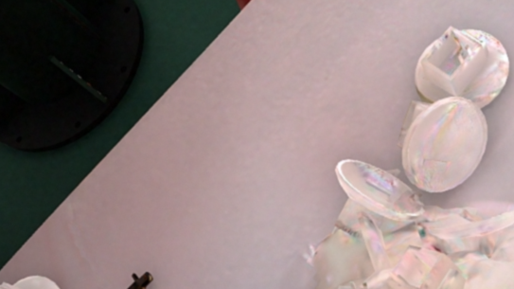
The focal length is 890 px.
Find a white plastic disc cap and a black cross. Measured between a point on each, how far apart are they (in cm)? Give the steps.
White plastic disc cap: at (483, 70), depth ≈ 31.1 cm
Black cross: at (141, 287), depth ≈ 33.2 cm
Gap in the image plane ≈ 14.7 cm
Depth gap = 33.2 - 31.1 = 2.1 cm
Distance = √(gap in the image plane² + depth gap²) = √(14.7² + 2.1²) = 14.8 cm
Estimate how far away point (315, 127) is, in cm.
33.5
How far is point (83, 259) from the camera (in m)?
0.351
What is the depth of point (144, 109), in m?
1.060
